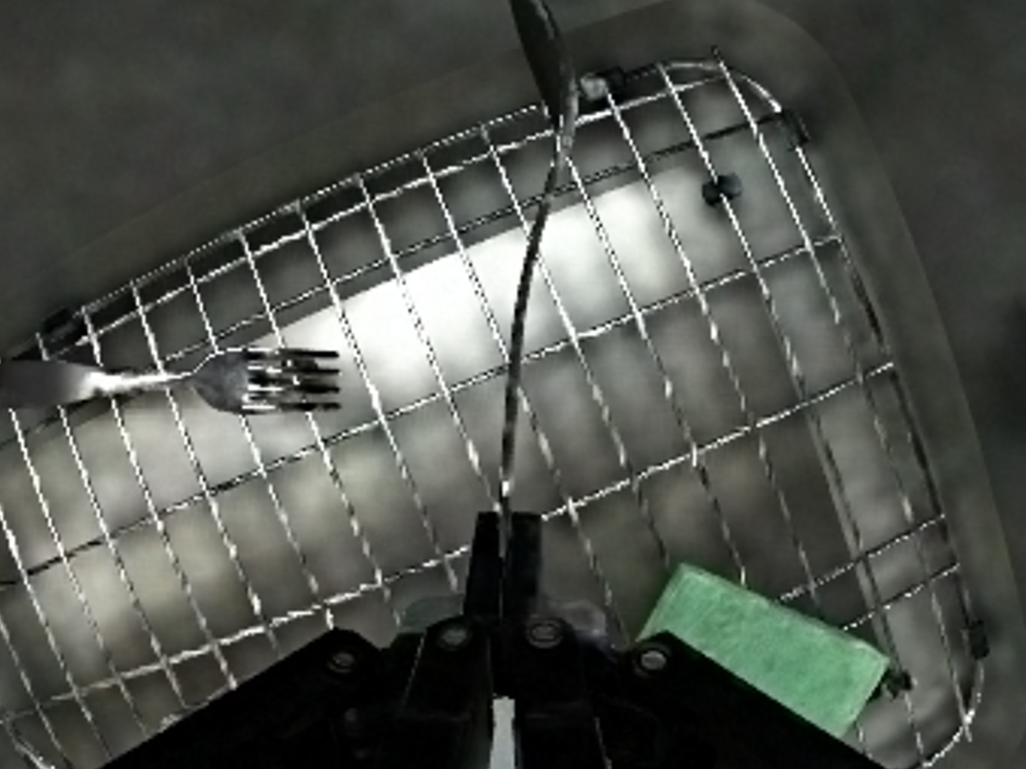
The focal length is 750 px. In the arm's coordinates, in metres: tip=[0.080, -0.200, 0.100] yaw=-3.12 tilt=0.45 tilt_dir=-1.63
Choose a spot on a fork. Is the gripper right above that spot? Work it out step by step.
Fork: pixel (40, 382)
Going straight down, the gripper lands at: (506, 482)
Error right in the picture ≈ -0.204 m
Error up in the picture ≈ 0.042 m
Picture right, in the arm's axes = (cos(yaw), sin(yaw)) = (cos(-3.12), sin(-3.12)) = (-1.000, -0.022)
Picture up, in the arm's axes = (-sin(yaw), cos(yaw)) = (0.022, -1.000)
Move = error right × picture right + error up × picture up = -0.204 × (-1.000, -0.022) + 0.042 × (0.022, -1.000) = (0.205, -0.038) m
Target = tip + move = (0.080, -0.200) + (0.205, -0.038) = (0.285, -0.238) m
Distance to move = √(0.205² + (-0.038)²) = 0.208 m
Lined up (within 0.02 m)? 0.208 ≥ 0.02, so no
